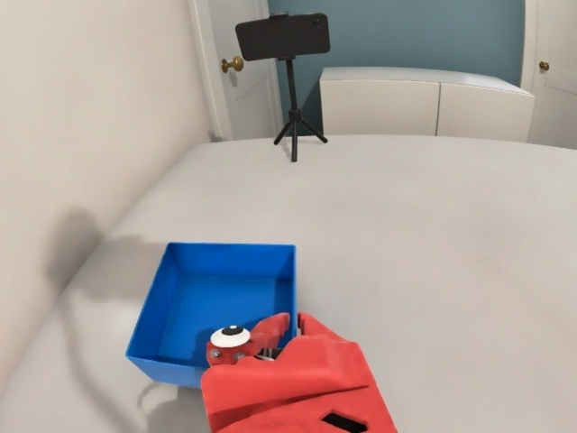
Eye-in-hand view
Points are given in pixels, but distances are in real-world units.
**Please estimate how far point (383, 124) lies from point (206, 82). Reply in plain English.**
It comes to 75.0 cm.

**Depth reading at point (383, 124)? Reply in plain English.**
Estimated at 111.3 cm.

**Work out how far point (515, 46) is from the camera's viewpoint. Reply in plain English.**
106.6 cm.

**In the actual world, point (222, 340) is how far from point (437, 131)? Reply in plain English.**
The distance is about 125.6 cm.

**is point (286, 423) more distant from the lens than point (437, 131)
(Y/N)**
N.

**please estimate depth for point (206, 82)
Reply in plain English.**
Roughly 68.7 cm from the viewpoint.

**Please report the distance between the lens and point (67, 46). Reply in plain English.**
It's about 26.5 cm away.

